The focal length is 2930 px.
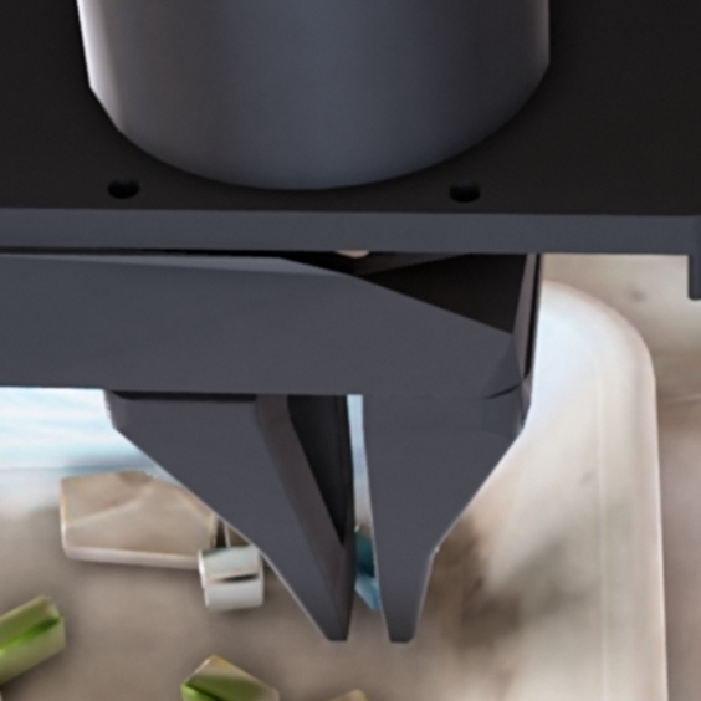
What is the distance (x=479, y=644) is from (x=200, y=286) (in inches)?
3.80

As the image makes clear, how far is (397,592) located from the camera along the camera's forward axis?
40.5cm

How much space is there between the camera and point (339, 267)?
0.352 m

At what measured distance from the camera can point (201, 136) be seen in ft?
1.113

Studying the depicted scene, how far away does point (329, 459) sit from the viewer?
41.8cm

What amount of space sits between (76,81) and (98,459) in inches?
4.53

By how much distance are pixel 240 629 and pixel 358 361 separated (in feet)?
0.310

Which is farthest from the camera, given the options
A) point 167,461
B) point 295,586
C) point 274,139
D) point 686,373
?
point 686,373

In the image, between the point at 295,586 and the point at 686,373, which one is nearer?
the point at 295,586

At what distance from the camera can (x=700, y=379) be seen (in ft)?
1.571

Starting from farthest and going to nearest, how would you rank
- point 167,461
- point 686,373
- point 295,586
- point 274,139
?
point 686,373, point 295,586, point 167,461, point 274,139

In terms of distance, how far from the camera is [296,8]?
0.324m

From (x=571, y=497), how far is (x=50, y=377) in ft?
0.322

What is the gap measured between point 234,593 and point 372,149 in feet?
0.379

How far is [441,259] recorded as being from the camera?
354mm

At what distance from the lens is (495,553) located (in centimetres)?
43.4

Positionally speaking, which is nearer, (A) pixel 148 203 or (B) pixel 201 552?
(A) pixel 148 203

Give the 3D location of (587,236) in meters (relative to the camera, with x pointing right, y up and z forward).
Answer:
(0.027, 0.013, 0.336)

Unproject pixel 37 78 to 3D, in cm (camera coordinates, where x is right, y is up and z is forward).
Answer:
(-3.9, 3.3, 36.0)

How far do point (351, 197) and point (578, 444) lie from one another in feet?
0.343

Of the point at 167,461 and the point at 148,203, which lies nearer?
the point at 148,203

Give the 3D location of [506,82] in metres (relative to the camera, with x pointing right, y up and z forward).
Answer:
(0.018, 0.031, 0.344)

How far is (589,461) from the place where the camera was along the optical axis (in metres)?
0.428
